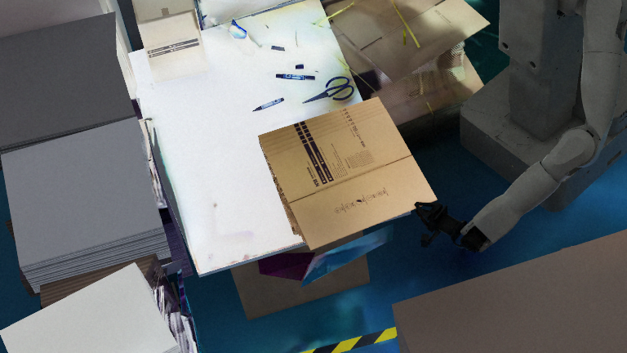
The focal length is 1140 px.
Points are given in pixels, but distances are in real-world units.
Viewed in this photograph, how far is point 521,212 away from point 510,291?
0.514 meters

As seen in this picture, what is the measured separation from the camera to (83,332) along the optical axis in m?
3.249

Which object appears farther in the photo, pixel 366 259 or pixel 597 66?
pixel 366 259

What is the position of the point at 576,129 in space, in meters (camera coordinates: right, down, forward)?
(0.790, -0.141, 3.430)

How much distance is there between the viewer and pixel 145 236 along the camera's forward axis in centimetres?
336.2

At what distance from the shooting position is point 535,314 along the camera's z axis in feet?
9.814

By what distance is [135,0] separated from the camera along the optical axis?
160.76 inches

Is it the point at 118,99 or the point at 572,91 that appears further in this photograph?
the point at 572,91

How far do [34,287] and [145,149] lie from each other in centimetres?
53.6

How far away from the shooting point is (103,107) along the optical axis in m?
3.528

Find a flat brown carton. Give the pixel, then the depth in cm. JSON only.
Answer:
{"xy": [305, 167], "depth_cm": 379.7}

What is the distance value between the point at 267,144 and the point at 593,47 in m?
1.140

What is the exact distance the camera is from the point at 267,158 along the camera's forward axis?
12.596 feet

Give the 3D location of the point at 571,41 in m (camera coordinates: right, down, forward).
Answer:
(0.839, -0.439, 3.715)

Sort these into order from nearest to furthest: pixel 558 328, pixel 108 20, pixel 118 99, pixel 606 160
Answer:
pixel 558 328
pixel 118 99
pixel 108 20
pixel 606 160

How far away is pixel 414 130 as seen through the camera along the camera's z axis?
4358 millimetres

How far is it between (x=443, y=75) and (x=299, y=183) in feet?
2.823

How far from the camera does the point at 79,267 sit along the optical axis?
342.2 cm
